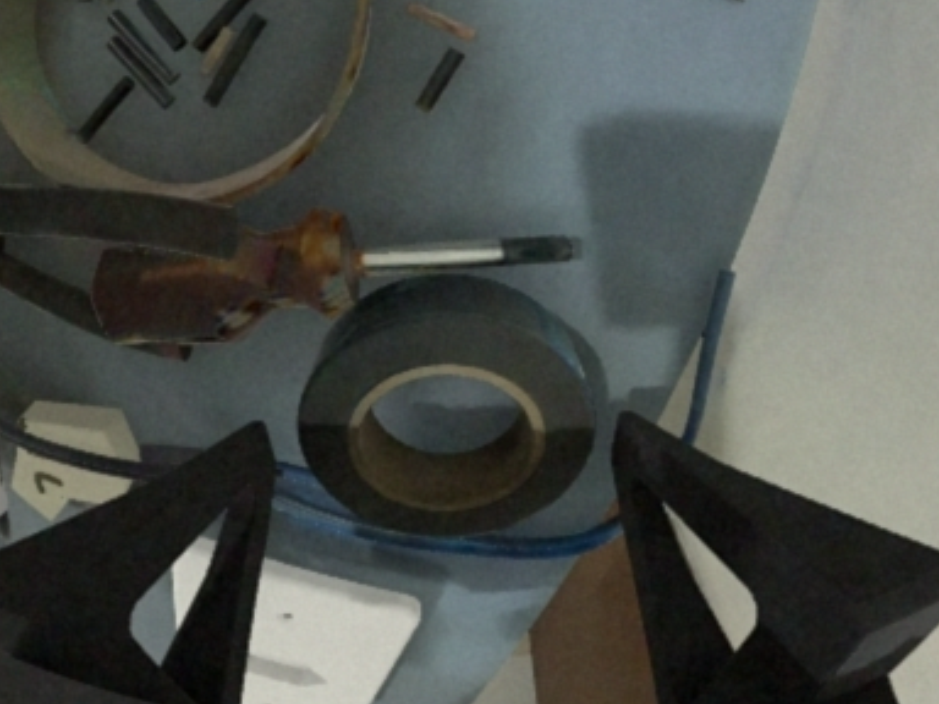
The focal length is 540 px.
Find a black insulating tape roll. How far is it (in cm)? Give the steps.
Position in the image: (338, 429)
Opposite edges: (298, 405), (594, 405)
Size in the image = 594 − 298 = 296 px
Real size ≈ 6.1 cm
Depth = focal length × real size ÷ size in the image = 540 × 6.1 ÷ 296 = 11.1 cm
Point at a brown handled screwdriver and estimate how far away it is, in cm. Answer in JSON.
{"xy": [201, 311], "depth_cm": 9.1}
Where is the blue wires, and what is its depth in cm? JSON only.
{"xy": [456, 548], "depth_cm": 14.9}
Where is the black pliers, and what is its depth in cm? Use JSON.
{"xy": [101, 218], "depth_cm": 8.2}
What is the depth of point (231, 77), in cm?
9.3
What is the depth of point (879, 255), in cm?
26.8
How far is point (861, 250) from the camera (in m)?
0.28
